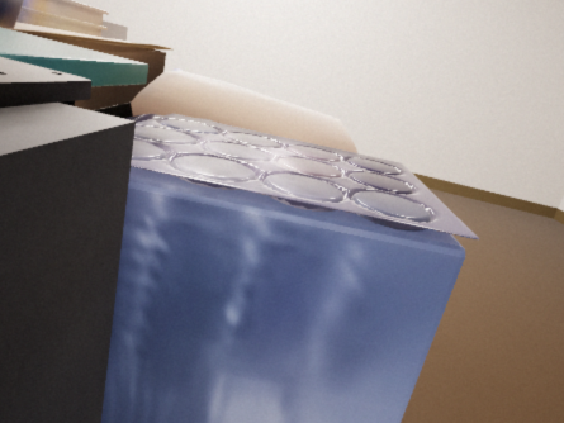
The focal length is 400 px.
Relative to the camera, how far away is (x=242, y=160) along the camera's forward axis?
346mm

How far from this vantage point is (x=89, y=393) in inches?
8.54

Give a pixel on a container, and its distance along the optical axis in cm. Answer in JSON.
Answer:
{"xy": [211, 129], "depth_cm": 44.3}

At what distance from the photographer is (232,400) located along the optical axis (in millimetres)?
322

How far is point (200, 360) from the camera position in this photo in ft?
1.02

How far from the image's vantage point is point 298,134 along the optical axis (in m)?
0.78

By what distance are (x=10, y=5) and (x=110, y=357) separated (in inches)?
24.06

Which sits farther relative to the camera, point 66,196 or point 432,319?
point 432,319

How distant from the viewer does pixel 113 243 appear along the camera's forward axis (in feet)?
0.65

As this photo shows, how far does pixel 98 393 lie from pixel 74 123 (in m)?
0.15

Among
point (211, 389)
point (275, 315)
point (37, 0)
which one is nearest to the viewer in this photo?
point (275, 315)

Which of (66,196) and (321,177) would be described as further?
(321,177)

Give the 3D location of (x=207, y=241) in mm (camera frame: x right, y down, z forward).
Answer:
(-51, 20, 277)

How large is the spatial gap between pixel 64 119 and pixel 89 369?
0.13 meters

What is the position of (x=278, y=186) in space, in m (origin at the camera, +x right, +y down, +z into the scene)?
(-0.002, -0.018, 0.284)

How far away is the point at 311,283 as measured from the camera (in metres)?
0.28

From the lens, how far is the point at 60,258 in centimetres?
15.2

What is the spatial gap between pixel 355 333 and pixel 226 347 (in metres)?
0.10
